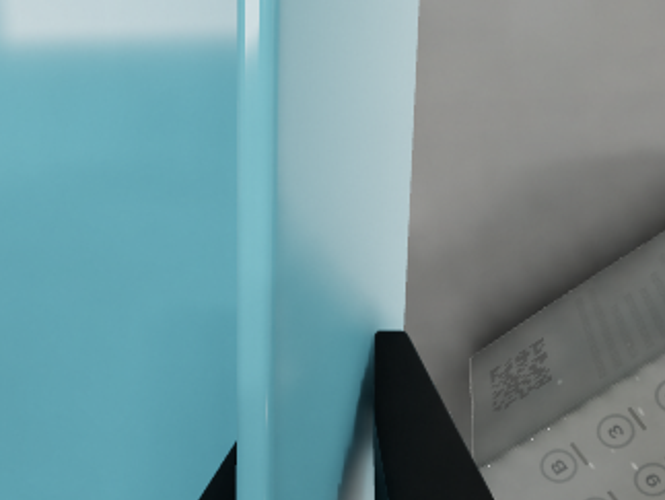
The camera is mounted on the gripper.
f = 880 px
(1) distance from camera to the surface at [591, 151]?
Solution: Maybe 34.5 cm.
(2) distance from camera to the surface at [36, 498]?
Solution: Maybe 19.3 cm.
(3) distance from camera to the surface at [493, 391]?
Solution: Maybe 34.2 cm.
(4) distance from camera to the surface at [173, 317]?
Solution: Maybe 17.0 cm.
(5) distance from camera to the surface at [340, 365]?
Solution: Maybe 8.8 cm.
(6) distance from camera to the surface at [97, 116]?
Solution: Maybe 15.9 cm.
